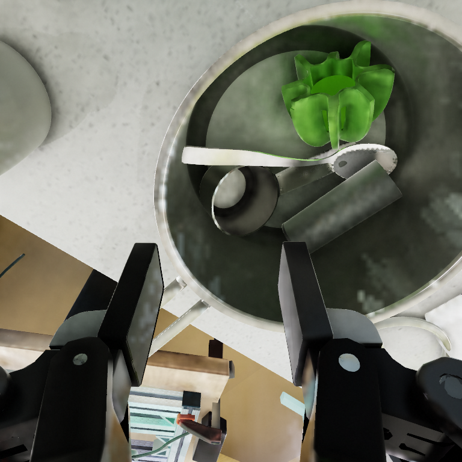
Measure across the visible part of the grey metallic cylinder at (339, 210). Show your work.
Physical size ≈ 3.1 cm
Edges: (328, 192), (351, 227)
Size in pixels = √((351 − 328)² + (227 − 192)²) = 42 px
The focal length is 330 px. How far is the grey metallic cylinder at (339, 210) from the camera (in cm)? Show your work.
Depth = focal length × physical size ÷ size in pixels = 330 × 3.1 ÷ 42 = 24.4 cm
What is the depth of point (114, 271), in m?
0.308
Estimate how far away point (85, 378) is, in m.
0.063
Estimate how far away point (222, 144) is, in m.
0.239
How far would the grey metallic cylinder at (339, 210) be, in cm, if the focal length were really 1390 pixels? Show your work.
Depth = focal length × physical size ÷ size in pixels = 1390 × 3.1 ÷ 42 = 102.6 cm
